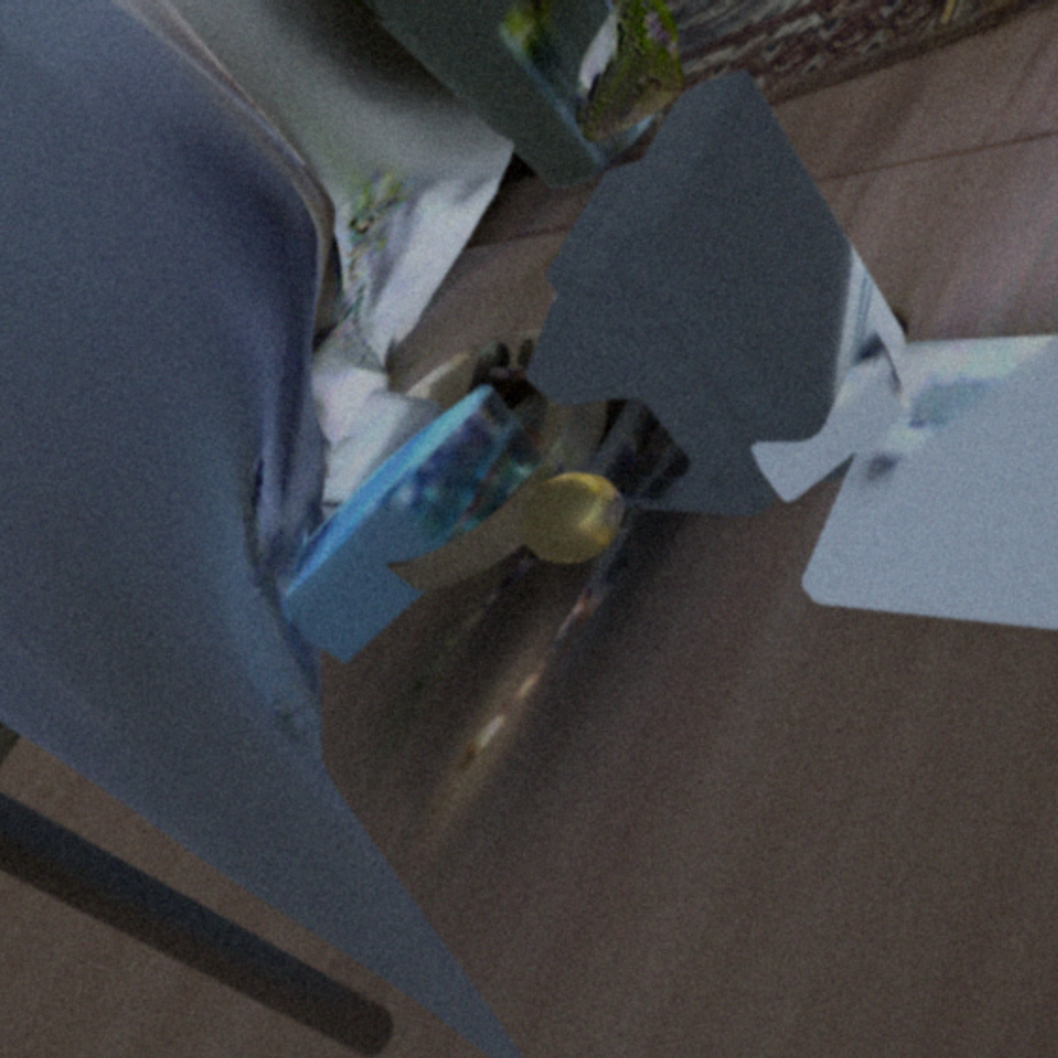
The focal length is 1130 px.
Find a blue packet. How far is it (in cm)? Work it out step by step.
Pixel: (439, 499)
Edge pixels: (301, 632), (511, 412)
Size in the image = sqrt((511 - 301)^2 + (632 - 412)^2) = 304 px
Physical size: about 17.6 cm
Depth = focal length * physical size / size in the image = 1130 * 17.6 / 304 = 65.4 cm
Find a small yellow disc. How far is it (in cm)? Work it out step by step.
Pixel: (586, 511)
Edge pixels: (521, 517), (622, 517)
Size in the image = 622 - 521 = 101 px
Physical size: about 5.4 cm
Depth = focal length * physical size / size in the image = 1130 * 5.4 / 101 = 60.4 cm
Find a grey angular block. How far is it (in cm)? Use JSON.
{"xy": [723, 273], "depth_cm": 44.5}
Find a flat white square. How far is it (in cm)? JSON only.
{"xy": [977, 458], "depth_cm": 46.0}
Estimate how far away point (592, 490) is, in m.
0.575
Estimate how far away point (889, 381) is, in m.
0.488
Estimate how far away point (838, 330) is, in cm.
49.8
